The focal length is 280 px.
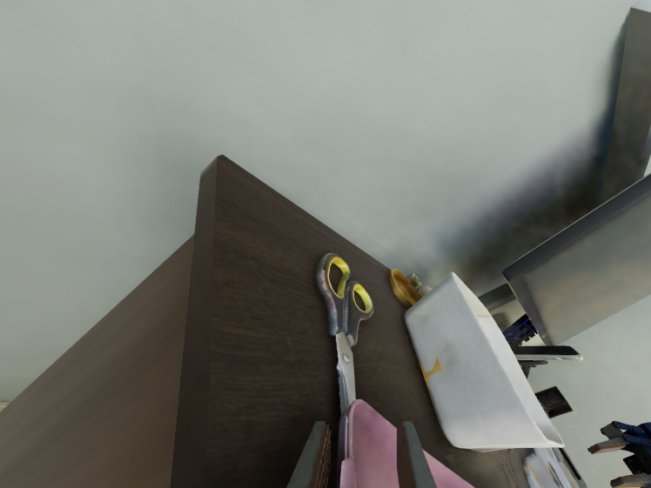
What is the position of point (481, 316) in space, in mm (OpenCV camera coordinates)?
(244, 114, 396)

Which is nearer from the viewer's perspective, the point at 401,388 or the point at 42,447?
the point at 401,388

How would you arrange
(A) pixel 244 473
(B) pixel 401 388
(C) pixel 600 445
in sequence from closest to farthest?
(A) pixel 244 473 → (B) pixel 401 388 → (C) pixel 600 445

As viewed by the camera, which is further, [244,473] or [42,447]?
[42,447]

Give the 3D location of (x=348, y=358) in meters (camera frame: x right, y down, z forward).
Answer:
(0.022, 0.090, 0.216)

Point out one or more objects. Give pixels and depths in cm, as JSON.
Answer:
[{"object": "white plastic tub", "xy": [491, 408], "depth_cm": 22.7}]

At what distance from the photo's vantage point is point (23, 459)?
34.0cm

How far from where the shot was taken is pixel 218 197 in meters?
0.23

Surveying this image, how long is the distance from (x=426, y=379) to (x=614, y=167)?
0.55 m

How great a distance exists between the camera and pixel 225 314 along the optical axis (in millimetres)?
171

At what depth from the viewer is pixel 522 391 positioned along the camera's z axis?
32.3 centimetres

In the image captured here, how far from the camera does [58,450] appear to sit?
0.966ft

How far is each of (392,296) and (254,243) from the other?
0.24m

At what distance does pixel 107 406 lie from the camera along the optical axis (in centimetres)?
26.8

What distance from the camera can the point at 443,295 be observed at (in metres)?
0.32

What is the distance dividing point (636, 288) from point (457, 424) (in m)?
0.67

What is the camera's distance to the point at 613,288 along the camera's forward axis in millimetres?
472

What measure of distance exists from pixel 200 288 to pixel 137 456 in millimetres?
124
